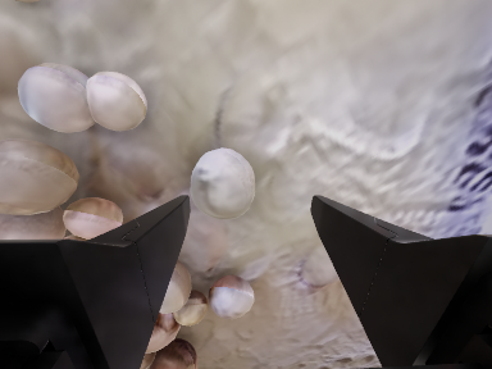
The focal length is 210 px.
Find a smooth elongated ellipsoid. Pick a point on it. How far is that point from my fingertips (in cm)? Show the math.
Where the fingertips would meet: pixel (251, 205), depth ~ 11.5 cm
Smooth elongated ellipsoid: pixel (12, 163), depth ~ 11.2 cm
Forward = object depth - fingertip depth = 11.2 - 11.5 = -0.3 cm
Right of the fingertips ~ -12.9 cm
Down from the fingertips ~ -2.2 cm
Total distance = sqrt(forward**2 + right**2 + down**2) = sqrt((-0.3)**2 + (-12.9)**2 + (-2.2)**2) = 13.1 cm
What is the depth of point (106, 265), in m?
0.049
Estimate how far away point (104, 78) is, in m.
0.115
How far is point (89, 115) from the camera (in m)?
0.123
